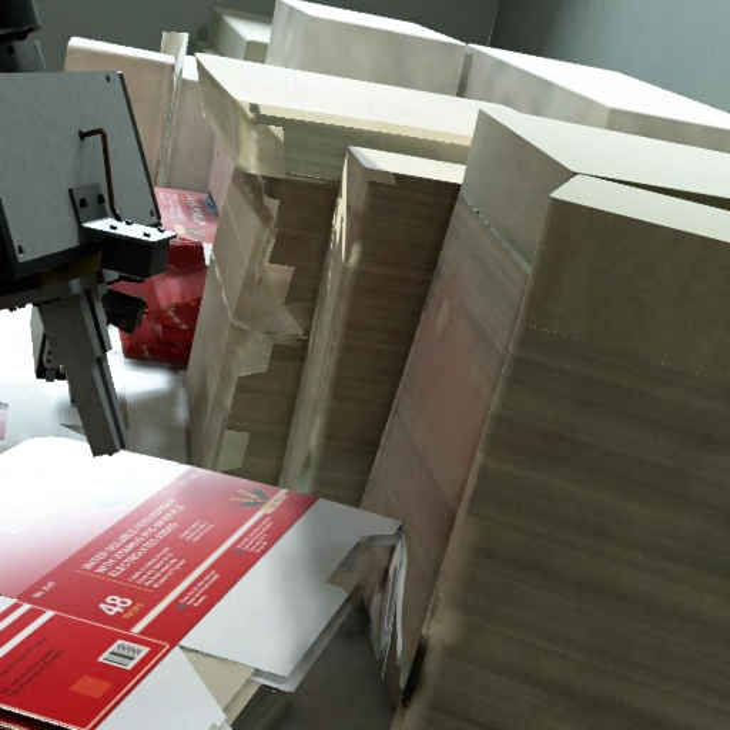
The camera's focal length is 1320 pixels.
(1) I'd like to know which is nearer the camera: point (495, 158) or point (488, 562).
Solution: Point (488, 562).
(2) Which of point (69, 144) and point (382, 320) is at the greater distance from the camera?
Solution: Point (382, 320).
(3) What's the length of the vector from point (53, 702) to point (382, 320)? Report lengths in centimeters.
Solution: 42 cm.
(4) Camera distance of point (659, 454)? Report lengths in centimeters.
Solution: 60 cm.
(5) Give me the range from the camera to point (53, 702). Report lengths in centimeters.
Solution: 59 cm.
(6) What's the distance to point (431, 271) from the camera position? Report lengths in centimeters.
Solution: 93 cm.
